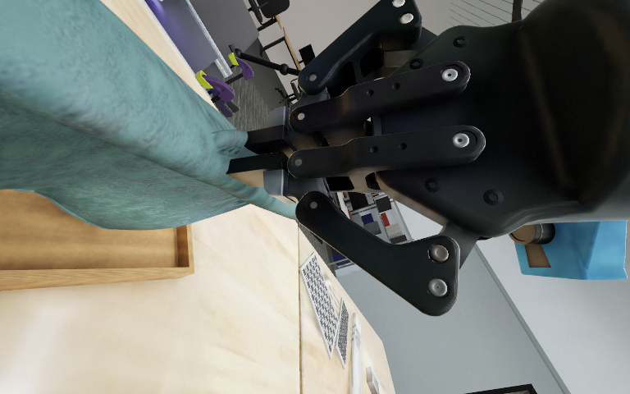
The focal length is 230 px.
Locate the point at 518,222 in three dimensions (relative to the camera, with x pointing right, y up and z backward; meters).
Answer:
(0.061, -0.007, -0.068)

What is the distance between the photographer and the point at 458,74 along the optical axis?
0.257ft

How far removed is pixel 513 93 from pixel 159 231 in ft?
1.13

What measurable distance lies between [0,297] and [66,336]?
0.172 feet

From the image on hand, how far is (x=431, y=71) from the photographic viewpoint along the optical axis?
81mm

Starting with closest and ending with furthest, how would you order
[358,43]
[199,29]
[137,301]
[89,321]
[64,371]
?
1. [358,43]
2. [64,371]
3. [89,321]
4. [137,301]
5. [199,29]

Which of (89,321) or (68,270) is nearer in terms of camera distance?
(68,270)

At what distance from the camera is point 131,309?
0.24 metres

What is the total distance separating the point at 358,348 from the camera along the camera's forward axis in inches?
37.54

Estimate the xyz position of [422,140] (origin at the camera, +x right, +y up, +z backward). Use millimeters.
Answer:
(35, 18, -76)

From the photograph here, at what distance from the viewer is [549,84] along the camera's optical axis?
0.07 m

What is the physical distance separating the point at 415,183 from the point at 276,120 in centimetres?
6.7

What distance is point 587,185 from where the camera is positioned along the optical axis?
60 millimetres

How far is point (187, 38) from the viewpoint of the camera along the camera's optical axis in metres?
0.59

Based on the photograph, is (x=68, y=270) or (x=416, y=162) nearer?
(x=416, y=162)

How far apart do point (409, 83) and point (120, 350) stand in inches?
12.37

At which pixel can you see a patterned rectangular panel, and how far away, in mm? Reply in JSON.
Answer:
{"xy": [340, 337], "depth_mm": 820}

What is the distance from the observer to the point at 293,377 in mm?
471

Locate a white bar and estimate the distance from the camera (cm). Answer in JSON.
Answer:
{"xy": [355, 375], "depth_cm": 79.0}

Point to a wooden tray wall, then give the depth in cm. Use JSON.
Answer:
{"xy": [14, 278], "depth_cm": 15.4}
